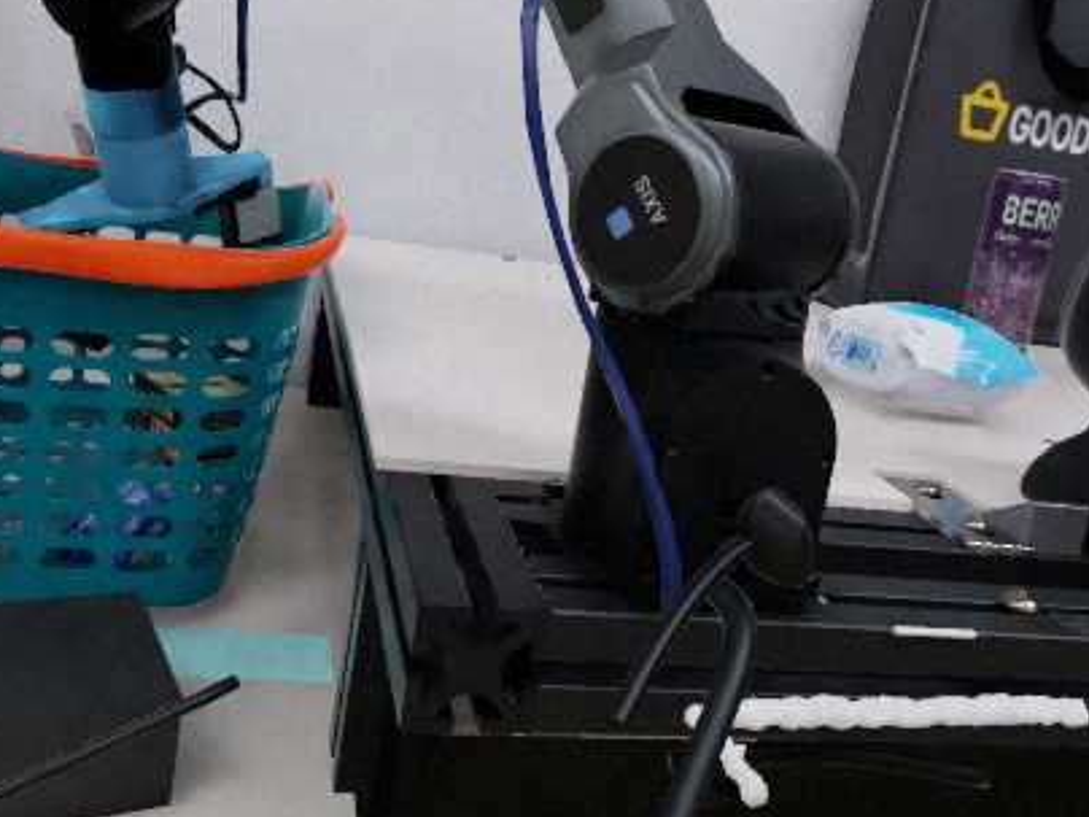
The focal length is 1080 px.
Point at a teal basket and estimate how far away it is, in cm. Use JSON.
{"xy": [55, 289], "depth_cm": 48.9}
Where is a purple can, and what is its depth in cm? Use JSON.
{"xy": [1012, 295], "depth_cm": 88.5}
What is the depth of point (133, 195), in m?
0.69
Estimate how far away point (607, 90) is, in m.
0.34
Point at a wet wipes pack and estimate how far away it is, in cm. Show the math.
Location: (888, 338)
Edges: (817, 343), (1037, 367)
Size in pixels = √((1037 − 817)² + (367 − 343)²) = 221 px
Real size ≈ 13.7 cm
Depth = focal length × real size ÷ size in pixels = 1080 × 13.7 ÷ 221 = 67.0 cm
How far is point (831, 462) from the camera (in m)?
0.34
